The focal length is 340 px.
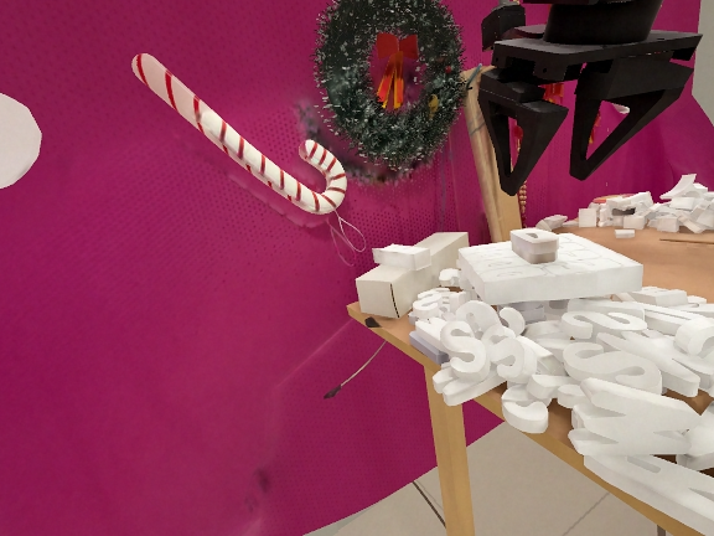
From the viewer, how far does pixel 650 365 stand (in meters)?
0.247

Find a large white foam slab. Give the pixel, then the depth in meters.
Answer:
[491,261], 0.413 meters

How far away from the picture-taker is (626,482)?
0.205 m

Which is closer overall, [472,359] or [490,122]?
[490,122]

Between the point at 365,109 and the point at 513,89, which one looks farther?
the point at 365,109

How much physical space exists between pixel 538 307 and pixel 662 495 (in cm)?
19.6

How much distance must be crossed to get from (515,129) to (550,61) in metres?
0.750

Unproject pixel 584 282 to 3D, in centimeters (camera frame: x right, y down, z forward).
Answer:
(22.8, 1.5, 33.8)

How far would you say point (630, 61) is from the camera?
19.8 cm

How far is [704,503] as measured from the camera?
18.4 centimetres

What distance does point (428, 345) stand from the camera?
0.377 meters

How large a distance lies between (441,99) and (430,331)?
1.625ft

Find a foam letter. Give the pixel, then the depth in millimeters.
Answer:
[684, 501], 187 millimeters

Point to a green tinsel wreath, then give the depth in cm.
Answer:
[342,77], 56.3 cm

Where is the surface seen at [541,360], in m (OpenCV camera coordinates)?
(0.158, 0.079, 0.288)

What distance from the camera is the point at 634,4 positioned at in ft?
0.606

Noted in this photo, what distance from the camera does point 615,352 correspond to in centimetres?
26.6

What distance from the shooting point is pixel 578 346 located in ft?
0.928

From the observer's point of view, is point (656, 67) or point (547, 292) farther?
point (547, 292)

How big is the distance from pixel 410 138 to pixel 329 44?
20.9cm
